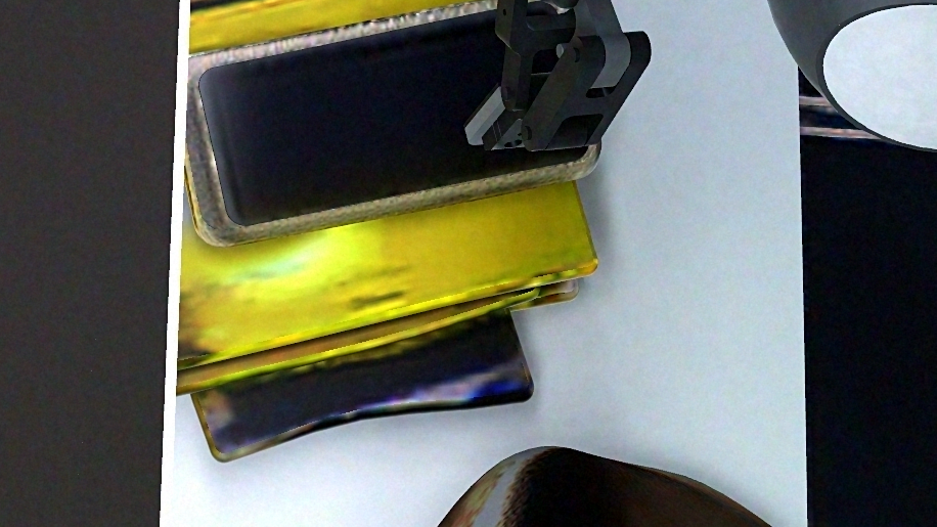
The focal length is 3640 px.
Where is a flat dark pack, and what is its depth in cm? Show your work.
Location: (302, 398)
Edges: (205, 439), (523, 353)
Size in the image = √((523 − 205)² + (439 − 353)²) = 329 px
Real size ≈ 12.4 cm
Distance = focal length × real size ÷ size in the image = 3640 × 12.4 ÷ 329 = 137.2 cm
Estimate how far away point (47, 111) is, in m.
0.75
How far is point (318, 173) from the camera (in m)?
1.35
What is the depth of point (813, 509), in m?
1.38
